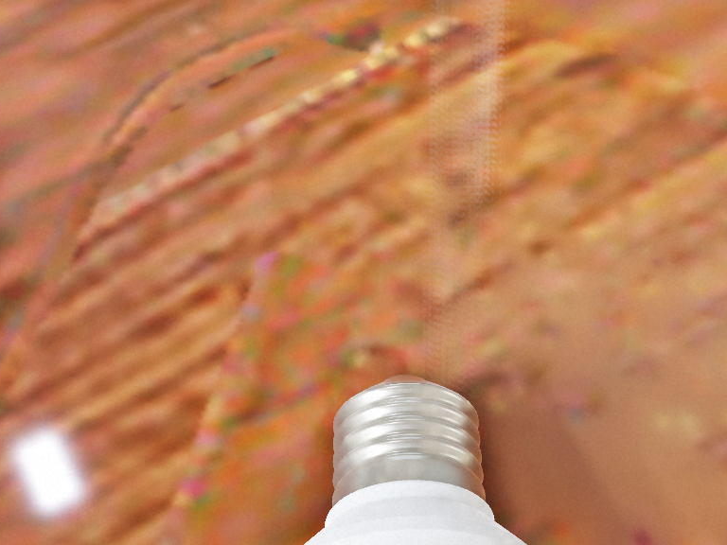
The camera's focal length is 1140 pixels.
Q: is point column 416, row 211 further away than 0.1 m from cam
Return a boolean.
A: true
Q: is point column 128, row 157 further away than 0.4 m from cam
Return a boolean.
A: false
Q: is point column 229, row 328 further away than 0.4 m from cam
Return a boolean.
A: false
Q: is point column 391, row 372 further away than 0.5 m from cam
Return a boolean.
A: false
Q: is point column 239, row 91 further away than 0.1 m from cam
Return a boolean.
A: true
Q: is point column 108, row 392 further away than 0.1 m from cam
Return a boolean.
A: true
